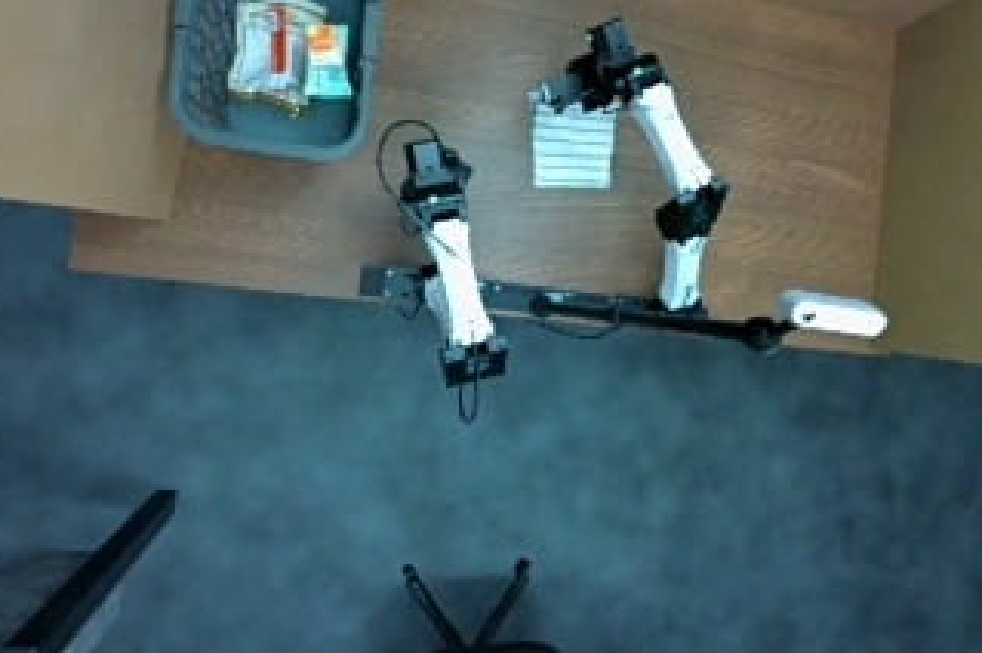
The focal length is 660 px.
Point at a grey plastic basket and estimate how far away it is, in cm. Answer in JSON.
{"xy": [343, 127], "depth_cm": 130.2}
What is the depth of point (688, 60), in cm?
149.3
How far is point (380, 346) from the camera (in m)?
2.08
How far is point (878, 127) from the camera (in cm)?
161.0
